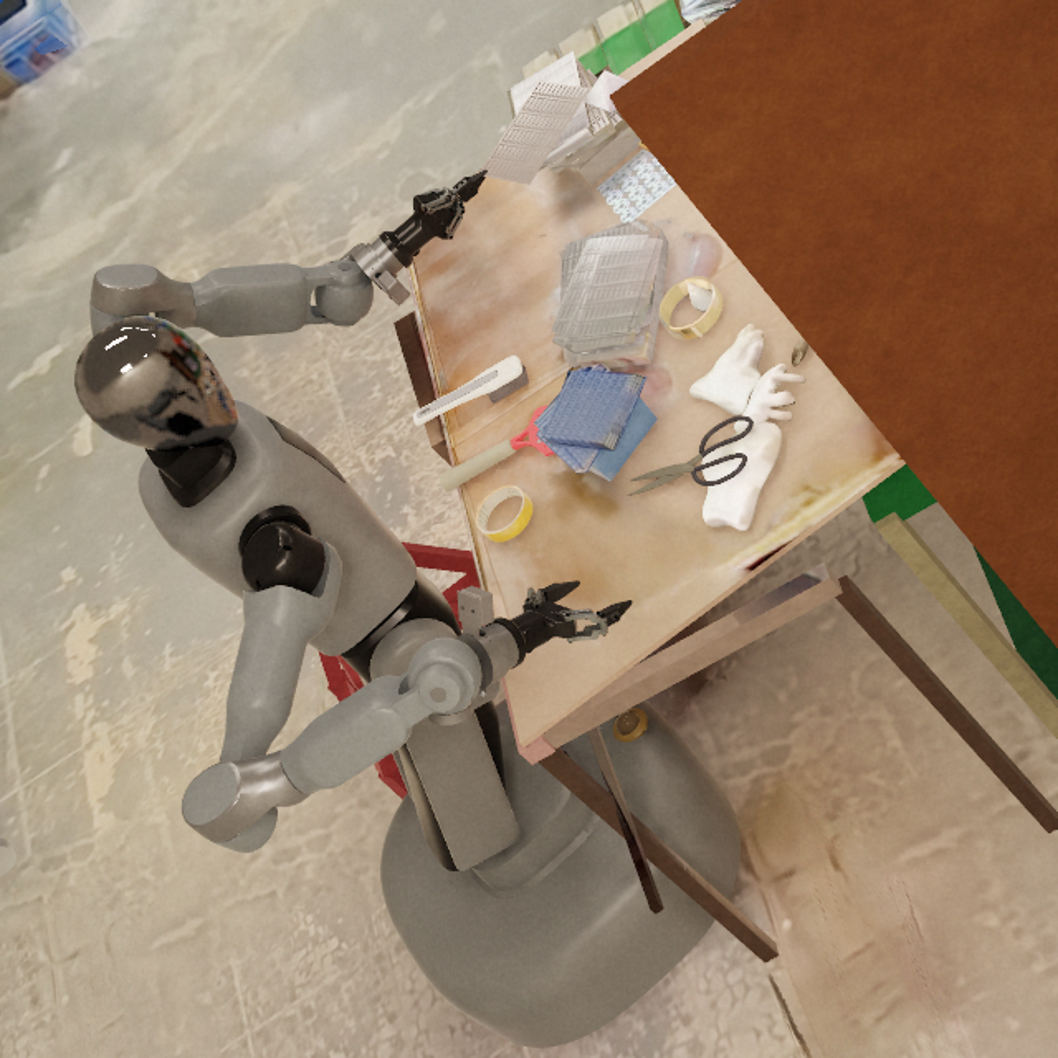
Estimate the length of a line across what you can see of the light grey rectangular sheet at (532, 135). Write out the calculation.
Physical span ≈ 19.1 cm
Edge pixels: (503, 180), (565, 84)
Span in pixels = √((565 − 503)² + (180 − 84)²) = 114 px
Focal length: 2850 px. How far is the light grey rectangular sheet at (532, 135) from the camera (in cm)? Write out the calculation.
Depth = focal length × physical span / span in pixels = 2850 × 19.1 / 114 = 477.5 cm
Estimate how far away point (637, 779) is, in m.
4.54
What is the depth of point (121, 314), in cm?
440.3
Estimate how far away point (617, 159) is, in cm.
457.5
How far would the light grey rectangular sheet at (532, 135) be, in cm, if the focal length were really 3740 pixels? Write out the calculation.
Depth = focal length × physical span / span in pixels = 3740 × 19.1 / 114 = 626.6 cm
